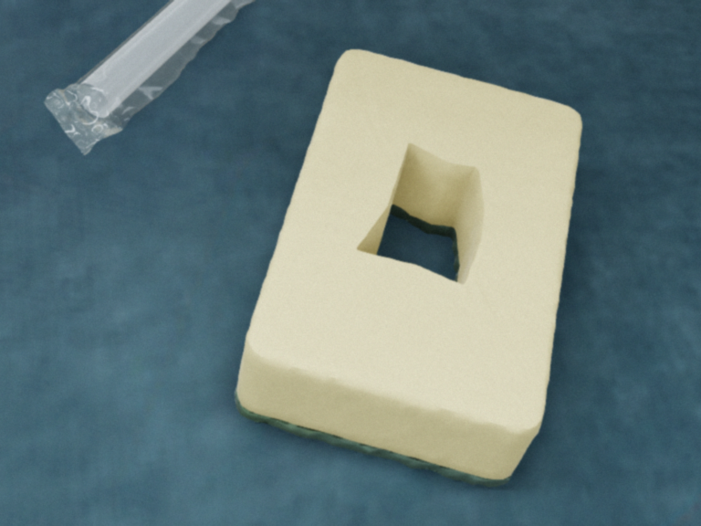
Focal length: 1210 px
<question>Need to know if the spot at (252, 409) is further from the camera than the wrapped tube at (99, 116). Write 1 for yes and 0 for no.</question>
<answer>0</answer>
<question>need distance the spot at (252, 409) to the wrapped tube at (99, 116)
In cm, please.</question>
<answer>10.0 centimetres</answer>
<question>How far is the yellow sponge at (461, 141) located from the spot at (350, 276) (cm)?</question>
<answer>5.7 centimetres</answer>
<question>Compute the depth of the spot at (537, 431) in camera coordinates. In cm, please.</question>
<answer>27.7 centimetres</answer>
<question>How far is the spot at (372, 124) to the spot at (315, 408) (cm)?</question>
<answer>8.2 centimetres</answer>
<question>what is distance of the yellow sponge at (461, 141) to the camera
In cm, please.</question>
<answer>32.4 centimetres</answer>
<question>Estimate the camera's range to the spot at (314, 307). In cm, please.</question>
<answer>28.3 centimetres</answer>
